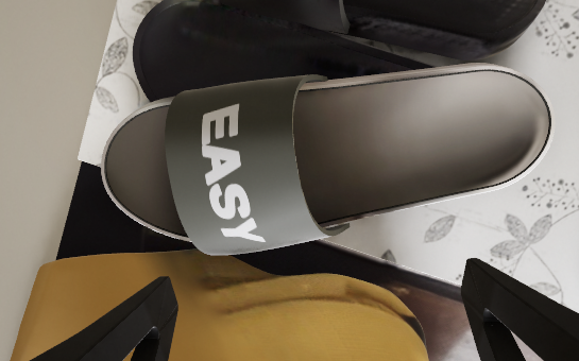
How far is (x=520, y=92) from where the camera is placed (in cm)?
22.9

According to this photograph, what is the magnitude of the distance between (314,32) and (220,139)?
0.114 metres

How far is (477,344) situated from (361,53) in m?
0.201

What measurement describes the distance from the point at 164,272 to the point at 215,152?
10.2cm

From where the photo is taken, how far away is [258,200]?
19.1 centimetres

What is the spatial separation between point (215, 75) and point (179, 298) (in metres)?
0.154

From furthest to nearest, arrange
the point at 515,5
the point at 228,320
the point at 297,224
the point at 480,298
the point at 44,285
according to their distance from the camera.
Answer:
the point at 44,285, the point at 515,5, the point at 228,320, the point at 297,224, the point at 480,298

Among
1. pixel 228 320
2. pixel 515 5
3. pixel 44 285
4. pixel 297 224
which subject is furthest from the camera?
pixel 44 285

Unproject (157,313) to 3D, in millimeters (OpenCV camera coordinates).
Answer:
(-37, 38, 106)

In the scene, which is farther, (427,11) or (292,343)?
(427,11)

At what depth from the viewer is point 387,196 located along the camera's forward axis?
241mm

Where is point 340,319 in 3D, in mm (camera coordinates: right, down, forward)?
(28, 77, 207)

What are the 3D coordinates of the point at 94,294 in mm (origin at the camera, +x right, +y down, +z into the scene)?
(-134, 78, 259)

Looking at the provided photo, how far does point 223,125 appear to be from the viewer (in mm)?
197

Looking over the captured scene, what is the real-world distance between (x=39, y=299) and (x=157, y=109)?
0.560ft

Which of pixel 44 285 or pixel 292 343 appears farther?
pixel 44 285

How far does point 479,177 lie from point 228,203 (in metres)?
0.158

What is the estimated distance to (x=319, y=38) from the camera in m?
0.257

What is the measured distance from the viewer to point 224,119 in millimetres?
198

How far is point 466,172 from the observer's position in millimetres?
236

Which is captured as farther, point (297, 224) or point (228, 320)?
point (228, 320)

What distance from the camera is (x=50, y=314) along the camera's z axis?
0.891ft

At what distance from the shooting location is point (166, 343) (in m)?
0.111
